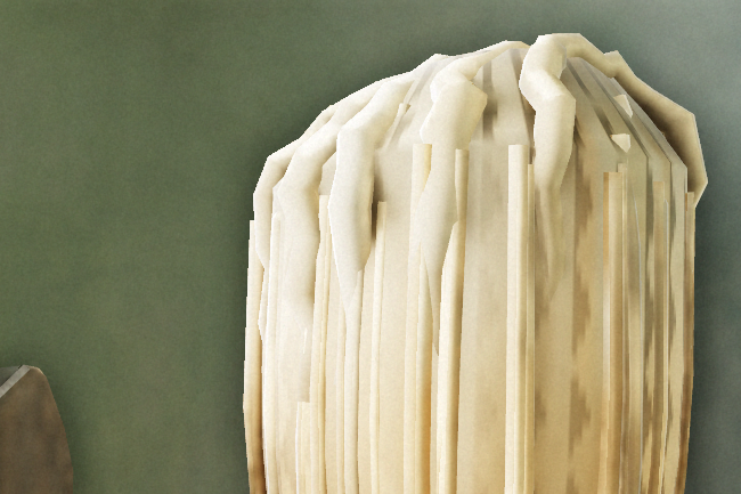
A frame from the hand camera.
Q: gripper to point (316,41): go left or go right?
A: left
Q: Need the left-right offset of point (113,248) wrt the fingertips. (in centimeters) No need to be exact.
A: 4 cm to the left
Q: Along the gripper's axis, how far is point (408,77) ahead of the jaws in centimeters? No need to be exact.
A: 1 cm
